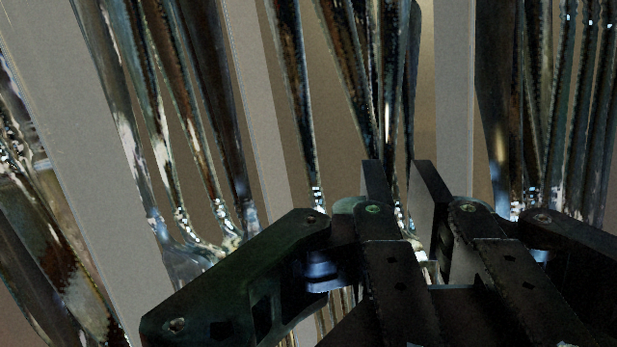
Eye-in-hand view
Gripper needs to go left or right to reach the dinner fork at pixel (175, 68)? Answer in a sentence.
Answer: The dinner fork at pixel (175, 68) lies to the gripper's left.
Tool tip moves 0.03 m along its heading. Still short of the dinner fork at pixel (175, 68) afterwards?
Answer: no
Determine the axial distance between the fingertips and the fork at pixel (394, 13). Answer in metres. Answer in a sentence.
Answer: Only counting the approach direction, the fork at pixel (394, 13) is forward of the fingertip plane by 0.015 m.
Estimate the gripper-frame move that brings the fingertips to the point at (543, 104). Answer in metres. Answer in a sentence.
Answer: Reaching the point at (543, 104) means the fingers travel 0.055 m to the right, 0.029 m up and 0.010 m forward.
Can you tell me the distance from the gripper's fingers to the point at (141, 85) (metres)? Reply in plain English.
Answer: Straight-line range from the fingertips to the point at (141, 85): 0.106 m.
The point at (388, 92) sideways from the fingers: how far (metres)? Answer in a sentence.
Answer: Taken left-right from the claw, the point at (388, 92) is located 0.003 m to the left.
What up/down adjustment of the end effector, in its own frame, centers it on the dinner fork at pixel (175, 68) (metres)? Answer in a sentence.
Answer: In the gripper's frame, the dinner fork at pixel (175, 68) sits relative to its pointing line, up or down, at 0.040 m up.
